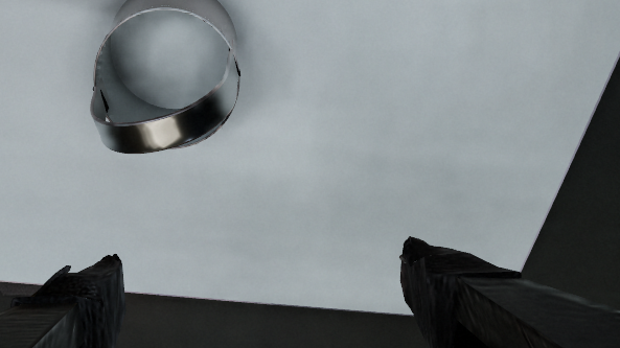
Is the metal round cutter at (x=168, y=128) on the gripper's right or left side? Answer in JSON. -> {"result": "left"}
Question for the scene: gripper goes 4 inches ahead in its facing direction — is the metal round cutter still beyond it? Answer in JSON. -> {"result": false}
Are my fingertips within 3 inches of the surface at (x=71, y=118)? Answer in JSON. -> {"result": false}
